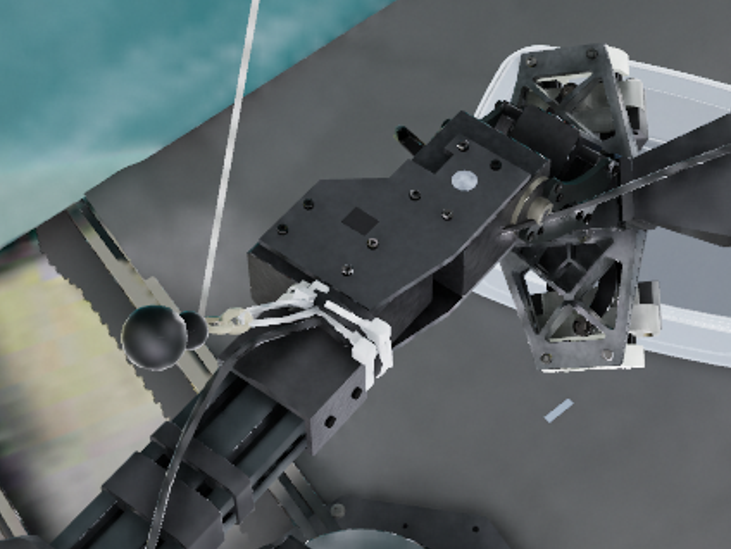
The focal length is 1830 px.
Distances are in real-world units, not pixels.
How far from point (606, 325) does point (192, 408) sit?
24.3 cm

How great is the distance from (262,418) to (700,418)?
458 millimetres

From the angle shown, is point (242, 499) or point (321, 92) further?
point (321, 92)

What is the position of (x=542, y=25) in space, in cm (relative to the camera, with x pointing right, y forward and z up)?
(11.5, 120.8, 16.3)

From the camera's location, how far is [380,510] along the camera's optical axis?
1.047 metres

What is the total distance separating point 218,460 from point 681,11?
2.110ft

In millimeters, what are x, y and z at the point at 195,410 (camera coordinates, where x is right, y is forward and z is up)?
(-62, 662, -49)

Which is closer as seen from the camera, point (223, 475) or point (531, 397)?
point (223, 475)

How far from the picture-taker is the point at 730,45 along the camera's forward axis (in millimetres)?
1183

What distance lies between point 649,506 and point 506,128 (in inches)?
12.67

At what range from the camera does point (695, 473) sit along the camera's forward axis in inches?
41.50

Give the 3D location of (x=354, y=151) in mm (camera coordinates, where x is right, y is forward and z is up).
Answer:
(-7, 1182, 79)

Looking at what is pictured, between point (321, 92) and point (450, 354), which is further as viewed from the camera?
point (321, 92)

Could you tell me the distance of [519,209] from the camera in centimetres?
73.5

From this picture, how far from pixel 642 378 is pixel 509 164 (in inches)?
15.03

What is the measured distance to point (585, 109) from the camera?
2.871 ft

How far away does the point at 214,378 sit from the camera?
0.668m

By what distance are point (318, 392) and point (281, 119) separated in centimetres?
54.4

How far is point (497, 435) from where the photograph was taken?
42.51 inches

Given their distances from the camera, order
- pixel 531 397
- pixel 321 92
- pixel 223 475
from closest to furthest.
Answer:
pixel 223 475
pixel 531 397
pixel 321 92

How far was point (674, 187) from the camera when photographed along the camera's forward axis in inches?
31.20

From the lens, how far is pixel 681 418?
1.071 meters

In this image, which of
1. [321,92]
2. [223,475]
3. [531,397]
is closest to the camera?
[223,475]
